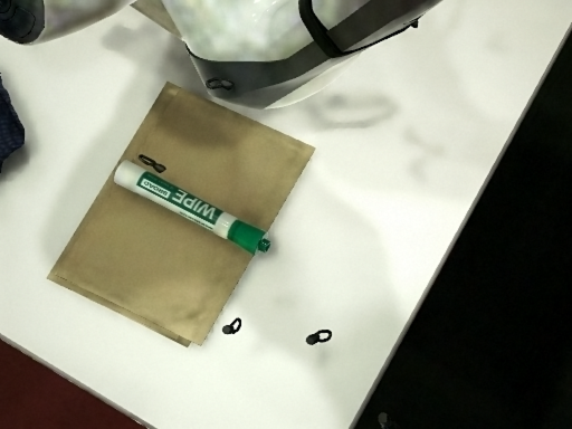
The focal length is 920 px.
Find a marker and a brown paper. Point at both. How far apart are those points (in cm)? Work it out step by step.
Marker: pixel (202, 216), depth ~ 63.1 cm
Brown paper: pixel (156, 107), depth ~ 68.7 cm
Gap in the image plane ~ 9.0 cm
Depth gap = 68.7 - 63.1 = 5.6 cm
Total distance = sqrt(gap in the image plane**2 + depth gap**2) = sqrt(9.0**2 + 5.6**2) = 10.6 cm
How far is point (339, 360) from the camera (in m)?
0.61
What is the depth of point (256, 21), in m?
0.43
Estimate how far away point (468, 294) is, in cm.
137.1
